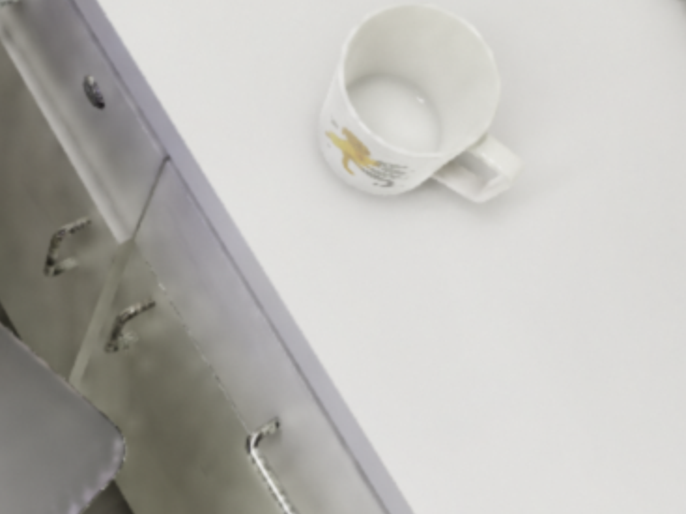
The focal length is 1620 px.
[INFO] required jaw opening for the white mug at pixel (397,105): 9.6 cm
